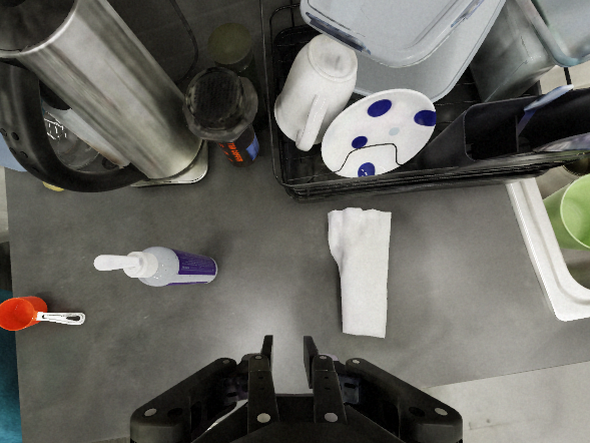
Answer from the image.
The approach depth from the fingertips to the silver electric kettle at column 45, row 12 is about 2.7 centimetres.
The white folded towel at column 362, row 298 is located 22.3 centimetres from the end effector's fingertips.
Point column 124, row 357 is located 37.2 centimetres from the end effector's fingertips.
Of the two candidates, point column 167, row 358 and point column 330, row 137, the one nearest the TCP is point column 330, row 137.
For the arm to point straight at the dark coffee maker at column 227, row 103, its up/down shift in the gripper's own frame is 25.5 centimetres up.
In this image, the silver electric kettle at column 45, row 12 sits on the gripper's left.
